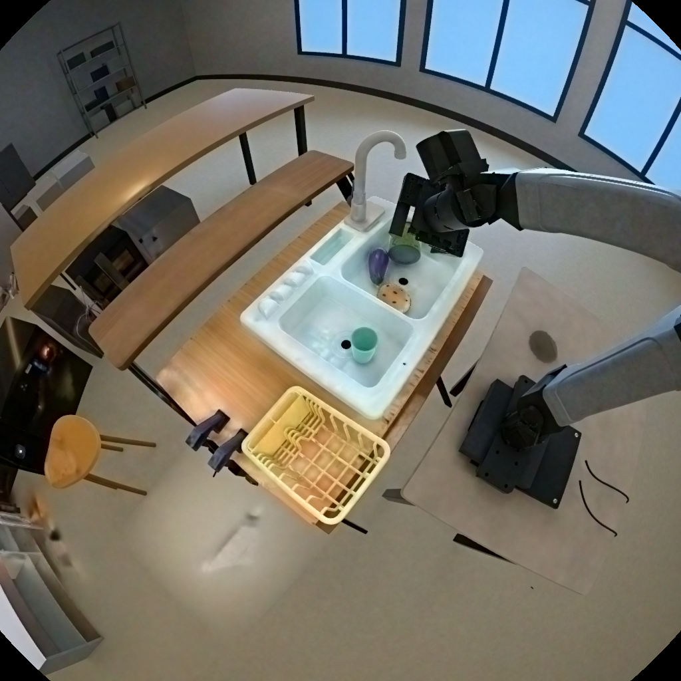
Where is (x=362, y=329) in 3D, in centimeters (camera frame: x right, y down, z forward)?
(3.3, -1.6, 45.4)

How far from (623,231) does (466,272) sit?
0.350 metres

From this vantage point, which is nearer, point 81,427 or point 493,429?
point 493,429

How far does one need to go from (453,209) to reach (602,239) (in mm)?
177

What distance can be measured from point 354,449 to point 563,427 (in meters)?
0.291

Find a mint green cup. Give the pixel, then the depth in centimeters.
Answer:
(365, 339), 47.5 centimeters

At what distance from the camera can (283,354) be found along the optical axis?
1.418 feet

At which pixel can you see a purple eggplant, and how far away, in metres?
(376, 275), 0.540 metres

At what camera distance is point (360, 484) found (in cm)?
43.4

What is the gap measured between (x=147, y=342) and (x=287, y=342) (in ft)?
0.787

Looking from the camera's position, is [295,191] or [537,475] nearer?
[537,475]

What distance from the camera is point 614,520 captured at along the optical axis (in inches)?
14.40

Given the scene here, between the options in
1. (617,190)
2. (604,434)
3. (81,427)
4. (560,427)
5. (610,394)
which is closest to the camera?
(617,190)

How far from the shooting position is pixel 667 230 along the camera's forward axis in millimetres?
117

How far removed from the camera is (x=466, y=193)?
0.272m

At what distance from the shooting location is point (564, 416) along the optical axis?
0.286 m

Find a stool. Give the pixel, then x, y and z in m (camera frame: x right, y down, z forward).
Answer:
(80, 439), at (-0.842, 0.322, 0.710)

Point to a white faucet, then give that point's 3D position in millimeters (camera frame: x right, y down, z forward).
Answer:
[360,171], at (32, -278, 454)

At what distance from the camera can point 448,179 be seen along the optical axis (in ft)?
1.004

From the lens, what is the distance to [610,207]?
15.6cm

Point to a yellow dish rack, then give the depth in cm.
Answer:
(271, 428), 42.3 cm

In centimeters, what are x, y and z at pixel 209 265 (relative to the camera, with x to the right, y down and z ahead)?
(-23.1, -13.1, 49.7)
